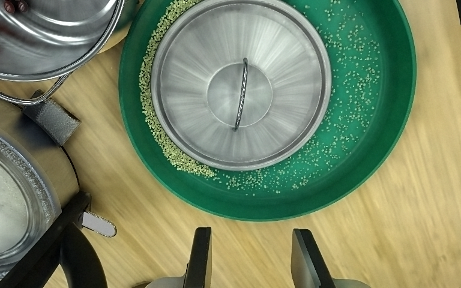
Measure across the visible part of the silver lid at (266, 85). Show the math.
Actual size ≈ 12.1 cm
Edge pixels: (150, 85), (331, 85)
Apparent size = 331 − 150 = 181 px
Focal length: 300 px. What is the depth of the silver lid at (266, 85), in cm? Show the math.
Depth = focal length × actual size / apparent size = 300 × 12.1 / 181 = 20.1 cm
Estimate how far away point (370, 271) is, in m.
0.285
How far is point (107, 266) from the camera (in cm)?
28.7
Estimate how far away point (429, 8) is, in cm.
18.4
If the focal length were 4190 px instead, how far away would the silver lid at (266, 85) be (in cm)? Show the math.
Depth = focal length × actual size / apparent size = 4190 × 12.1 / 181 = 280.1 cm
